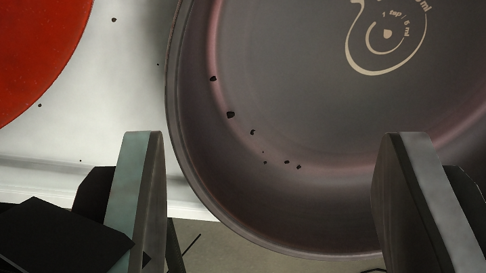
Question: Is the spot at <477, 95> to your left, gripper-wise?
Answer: nope

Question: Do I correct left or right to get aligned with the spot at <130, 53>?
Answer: That's left.

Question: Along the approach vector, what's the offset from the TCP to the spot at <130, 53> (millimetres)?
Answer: 218mm forward.

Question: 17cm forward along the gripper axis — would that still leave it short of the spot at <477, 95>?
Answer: yep

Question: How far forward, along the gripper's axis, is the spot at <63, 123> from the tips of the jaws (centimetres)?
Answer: 20.6cm ahead.

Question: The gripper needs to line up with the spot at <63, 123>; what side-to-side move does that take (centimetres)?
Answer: 11.0cm left to line up with the spot at <63, 123>.

